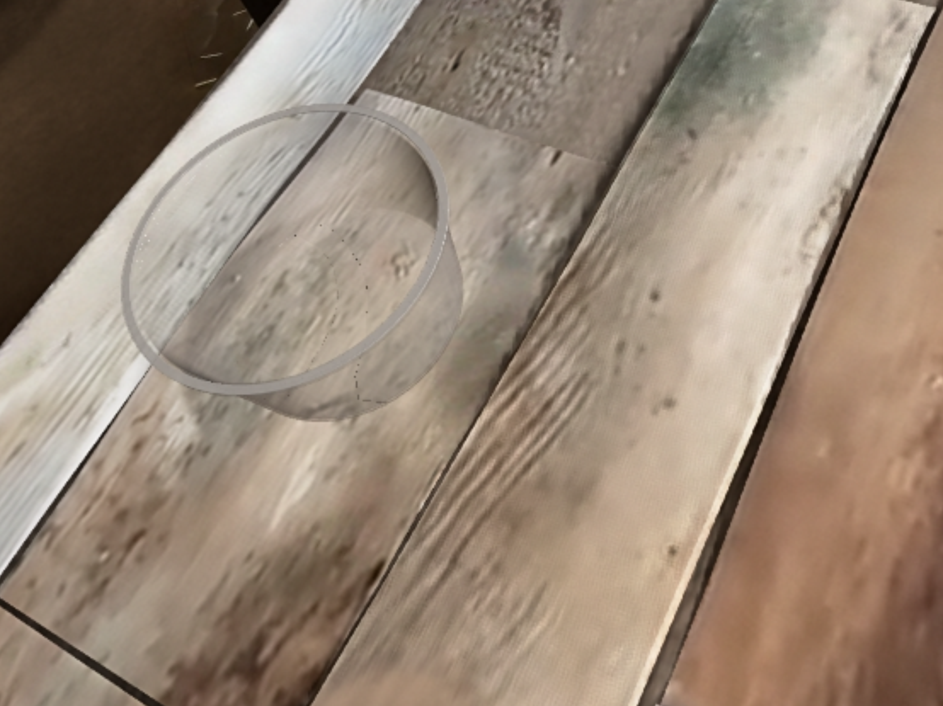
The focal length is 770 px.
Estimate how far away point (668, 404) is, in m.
0.292
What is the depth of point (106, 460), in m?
0.327
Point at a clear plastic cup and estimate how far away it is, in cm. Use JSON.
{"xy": [383, 330], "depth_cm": 25.9}
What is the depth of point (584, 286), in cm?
31.8
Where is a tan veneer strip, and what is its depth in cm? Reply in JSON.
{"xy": [664, 283], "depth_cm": 31.4}
